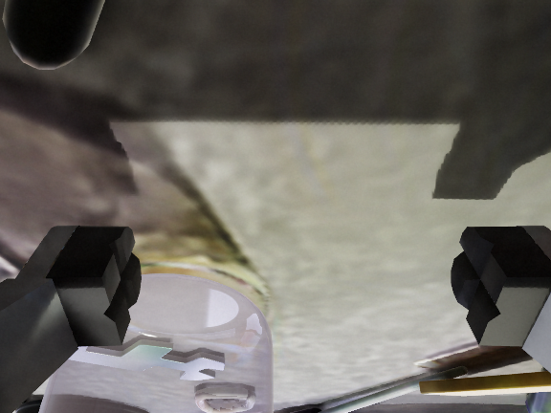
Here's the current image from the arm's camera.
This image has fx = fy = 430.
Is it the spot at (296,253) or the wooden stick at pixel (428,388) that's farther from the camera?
wooden stick at pixel (428,388)
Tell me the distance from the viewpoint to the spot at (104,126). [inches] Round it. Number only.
3
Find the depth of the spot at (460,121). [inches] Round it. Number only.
3
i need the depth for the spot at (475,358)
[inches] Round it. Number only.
7
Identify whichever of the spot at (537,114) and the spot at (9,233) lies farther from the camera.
spot at (9,233)
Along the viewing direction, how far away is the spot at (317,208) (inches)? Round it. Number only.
4
